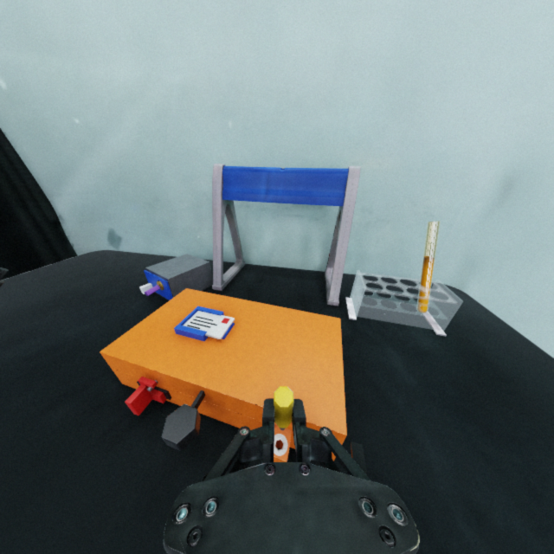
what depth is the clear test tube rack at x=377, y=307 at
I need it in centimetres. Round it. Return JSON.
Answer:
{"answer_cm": 33}
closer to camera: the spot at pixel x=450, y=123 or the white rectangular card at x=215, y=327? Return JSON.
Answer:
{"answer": "white rectangular card at x=215, y=327"}
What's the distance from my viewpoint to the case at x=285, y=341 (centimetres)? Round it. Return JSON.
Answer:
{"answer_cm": 22}
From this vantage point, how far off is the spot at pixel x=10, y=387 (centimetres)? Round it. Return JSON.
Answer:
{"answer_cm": 23}
